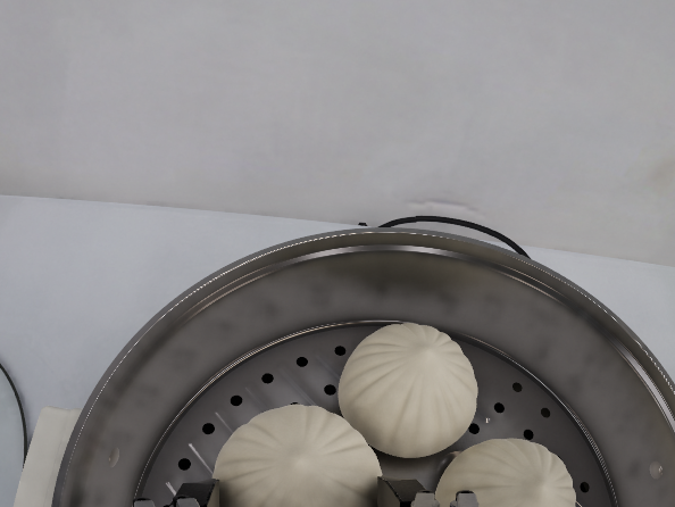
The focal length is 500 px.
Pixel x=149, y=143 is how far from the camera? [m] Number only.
0.514
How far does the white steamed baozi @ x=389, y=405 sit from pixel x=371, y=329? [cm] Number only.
8.0
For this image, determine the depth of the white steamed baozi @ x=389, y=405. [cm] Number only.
23.9
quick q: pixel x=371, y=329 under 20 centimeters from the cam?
no
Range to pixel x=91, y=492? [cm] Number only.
17.8
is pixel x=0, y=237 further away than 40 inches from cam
no
